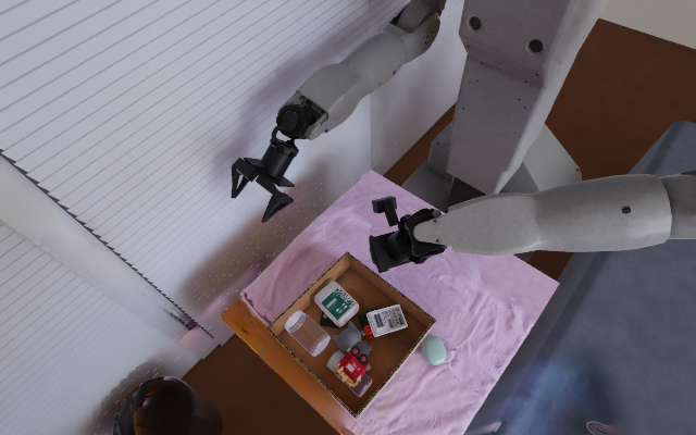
(1) Would the white green swab container @ column 335, row 306 go between two walls 100 mm apart?
A. Yes
B. No
Solution: A
(2) What's the actual width across the clear plastic jar @ column 303, row 331?
A. 54 mm
B. 76 mm
C. 27 mm
D. 38 mm
Solution: A
(3) What's the physical length of the clear plastic jar @ column 303, row 331?
A. 63 mm
B. 99 mm
C. 40 mm
Solution: B
(4) From this vantage point, how far off is the red toy train car @ column 349, row 361?
A. 372 mm
B. 781 mm
Solution: B
